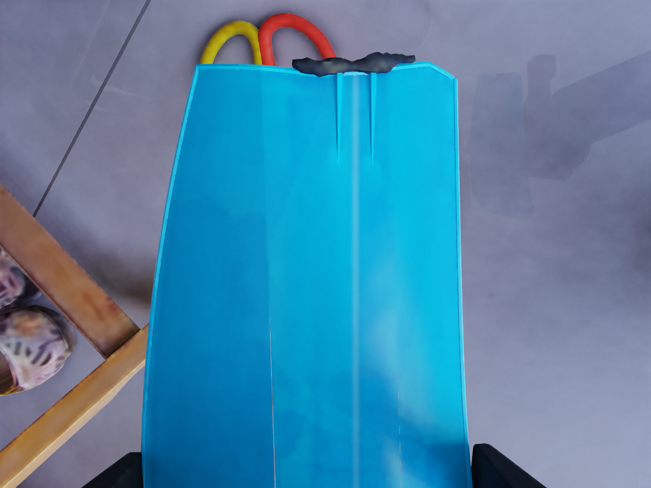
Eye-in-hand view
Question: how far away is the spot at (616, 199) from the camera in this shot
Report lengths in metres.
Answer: 0.311

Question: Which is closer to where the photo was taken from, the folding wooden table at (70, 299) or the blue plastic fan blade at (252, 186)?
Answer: blue plastic fan blade

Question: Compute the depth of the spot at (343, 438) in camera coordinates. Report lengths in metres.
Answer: 0.091

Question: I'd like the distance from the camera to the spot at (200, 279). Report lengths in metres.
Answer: 0.094

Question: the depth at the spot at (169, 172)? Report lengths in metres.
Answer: 0.420

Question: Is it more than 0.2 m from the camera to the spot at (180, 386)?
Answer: no

